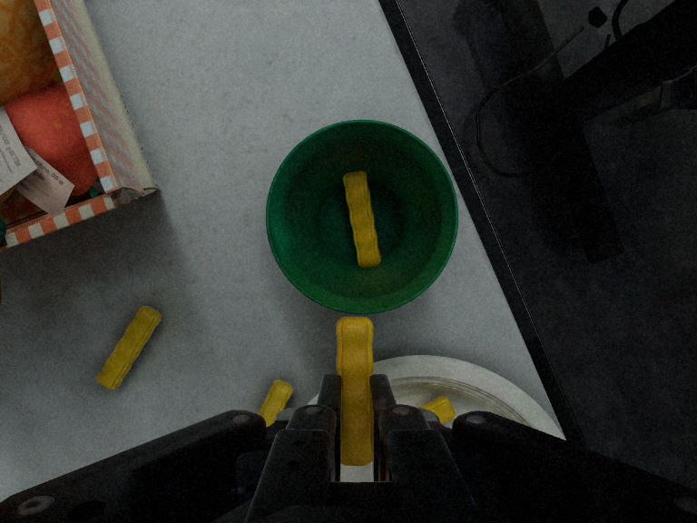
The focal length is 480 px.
Looking at this photo, what's the depth of the yellow toy fry at <115, 367>? Answer: about 0.275 m
Distance of the spot at <683, 353> from the lens? Answer: about 1.147 m
distance camera the spot at <257, 3> Answer: about 0.272 m
what is distance of the spot at <612, 377> to the camera Answer: about 1.154 m
How far into the scene is the spot at <39, 323>, counting from the camera? Answer: about 0.286 m
How far away from the viewer does the spot at <314, 309> sit? Answer: about 0.282 m
Give the depth of the spot at <456, 158> relative to the camera. Answer: about 0.336 m
